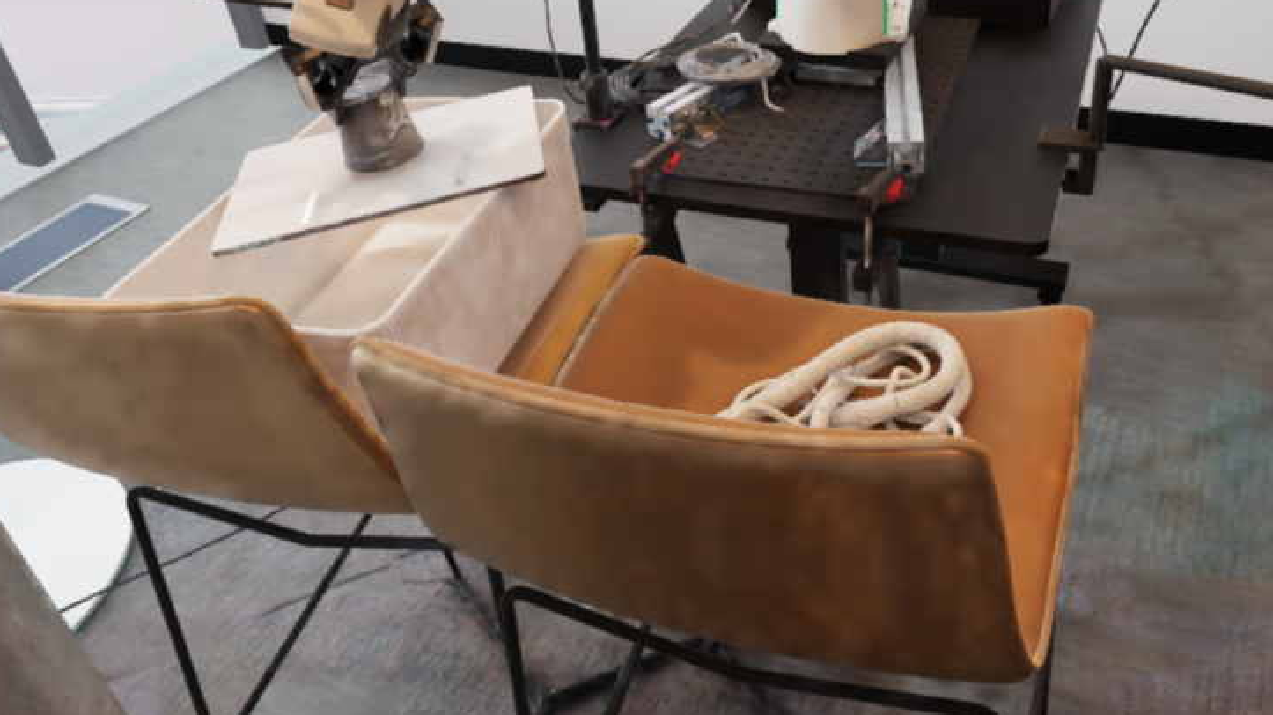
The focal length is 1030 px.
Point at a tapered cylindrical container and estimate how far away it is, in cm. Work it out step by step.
Location: (377, 118)
Edges: (370, 74), (386, 170)
Span in pixels = sqrt((386 - 370)^2 + (170 - 74)^2) = 97 px
Real span ≈ 9.4 cm
Depth = focal length * real span / span in pixels = 1030 * 9.4 / 97 = 99.8 cm
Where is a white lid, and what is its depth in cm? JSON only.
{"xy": [479, 148], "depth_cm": 97.7}
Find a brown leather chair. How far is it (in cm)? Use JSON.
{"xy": [279, 421], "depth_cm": 69.1}
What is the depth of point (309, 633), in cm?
161.6
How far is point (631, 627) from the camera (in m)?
0.80
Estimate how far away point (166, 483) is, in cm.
79.9
